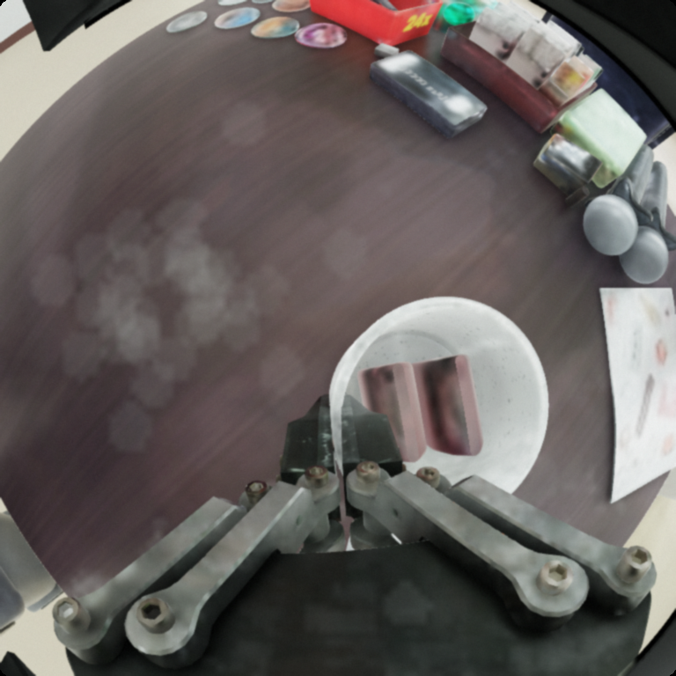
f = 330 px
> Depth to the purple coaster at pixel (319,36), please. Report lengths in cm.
25.6 centimeters
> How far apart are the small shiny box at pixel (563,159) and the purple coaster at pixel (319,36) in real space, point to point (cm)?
29.0 centimeters
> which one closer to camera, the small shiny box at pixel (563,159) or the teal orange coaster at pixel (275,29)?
the small shiny box
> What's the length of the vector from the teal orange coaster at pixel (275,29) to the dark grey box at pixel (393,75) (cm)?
17.6 centimeters
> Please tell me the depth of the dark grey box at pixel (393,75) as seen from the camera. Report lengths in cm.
23.0 centimeters
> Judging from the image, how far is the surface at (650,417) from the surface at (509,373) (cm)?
25.9 centimeters
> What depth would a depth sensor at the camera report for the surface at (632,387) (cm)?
22.0 centimeters
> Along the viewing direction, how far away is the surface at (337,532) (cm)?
7.1 centimeters
